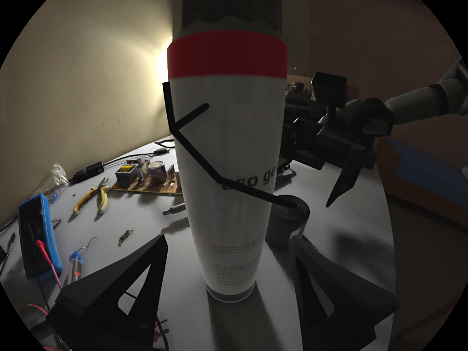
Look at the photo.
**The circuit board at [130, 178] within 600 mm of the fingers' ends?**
yes

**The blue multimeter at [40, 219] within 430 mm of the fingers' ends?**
yes

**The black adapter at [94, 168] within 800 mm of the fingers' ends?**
yes

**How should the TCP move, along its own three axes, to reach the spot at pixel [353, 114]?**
right by 201 mm, up by 77 mm, forward by 177 mm

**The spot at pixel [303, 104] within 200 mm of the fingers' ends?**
no

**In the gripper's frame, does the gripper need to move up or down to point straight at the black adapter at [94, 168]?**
down

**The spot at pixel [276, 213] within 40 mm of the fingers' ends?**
no

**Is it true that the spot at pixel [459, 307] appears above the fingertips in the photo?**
no

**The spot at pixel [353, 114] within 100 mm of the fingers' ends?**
no

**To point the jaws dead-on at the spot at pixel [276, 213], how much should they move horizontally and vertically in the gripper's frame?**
right by 51 mm, down by 34 mm

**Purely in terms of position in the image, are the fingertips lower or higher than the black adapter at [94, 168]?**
lower

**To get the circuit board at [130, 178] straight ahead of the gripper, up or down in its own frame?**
down

